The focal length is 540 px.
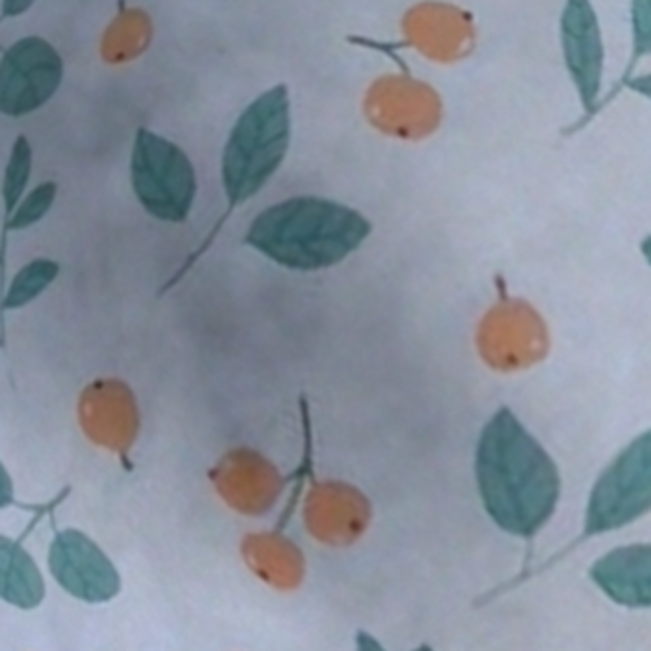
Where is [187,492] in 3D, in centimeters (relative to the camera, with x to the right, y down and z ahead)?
(-4.6, 5.2, 16.8)

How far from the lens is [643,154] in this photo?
0.146 m

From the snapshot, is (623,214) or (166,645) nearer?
(623,214)

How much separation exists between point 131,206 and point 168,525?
0.104m

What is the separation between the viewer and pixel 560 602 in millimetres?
159

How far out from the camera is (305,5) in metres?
0.157

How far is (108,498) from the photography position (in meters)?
0.175

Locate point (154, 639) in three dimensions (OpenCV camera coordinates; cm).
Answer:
(-7.1, 11.6, 17.8)

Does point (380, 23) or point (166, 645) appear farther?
point (166, 645)

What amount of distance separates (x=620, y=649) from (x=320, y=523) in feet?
0.416

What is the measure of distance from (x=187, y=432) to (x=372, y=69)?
0.413 feet

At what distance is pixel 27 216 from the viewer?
17.3 centimetres

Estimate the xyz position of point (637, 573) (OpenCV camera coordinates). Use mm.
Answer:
(108, 88, 155)

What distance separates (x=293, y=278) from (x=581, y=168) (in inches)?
3.72

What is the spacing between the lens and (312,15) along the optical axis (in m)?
0.157

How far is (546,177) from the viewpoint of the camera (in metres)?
0.151

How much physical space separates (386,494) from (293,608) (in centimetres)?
5.2

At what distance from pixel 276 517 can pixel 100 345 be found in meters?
0.081

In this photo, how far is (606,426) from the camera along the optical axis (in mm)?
154

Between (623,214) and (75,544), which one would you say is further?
(75,544)

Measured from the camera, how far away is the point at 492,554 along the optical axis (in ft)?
0.524
